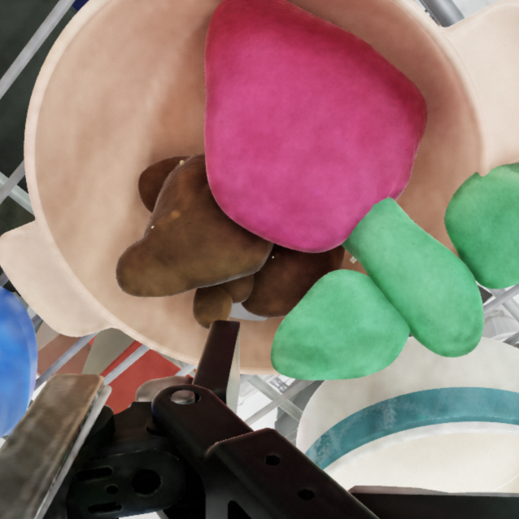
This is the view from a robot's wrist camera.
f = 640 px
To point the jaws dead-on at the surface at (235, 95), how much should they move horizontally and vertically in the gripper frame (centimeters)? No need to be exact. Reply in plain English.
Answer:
The sideways and vertical offset from the gripper's axis to the surface at (235, 95) is 4 cm left and 7 cm up.
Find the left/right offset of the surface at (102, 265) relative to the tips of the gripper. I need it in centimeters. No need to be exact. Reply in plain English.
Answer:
Compared with the fingertips, the surface at (102, 265) sits off to the side by 8 cm left.
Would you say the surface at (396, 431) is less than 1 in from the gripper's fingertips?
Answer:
no
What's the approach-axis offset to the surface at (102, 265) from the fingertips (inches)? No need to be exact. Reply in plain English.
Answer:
Ignoring sideways offset, the surface at (102, 265) is ahead of the fingertips along the approach axis by 1 in.
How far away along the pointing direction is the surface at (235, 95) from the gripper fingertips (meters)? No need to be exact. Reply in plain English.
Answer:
The gripper's remaining advance to be level with the surface at (235, 95) is 0.01 m.
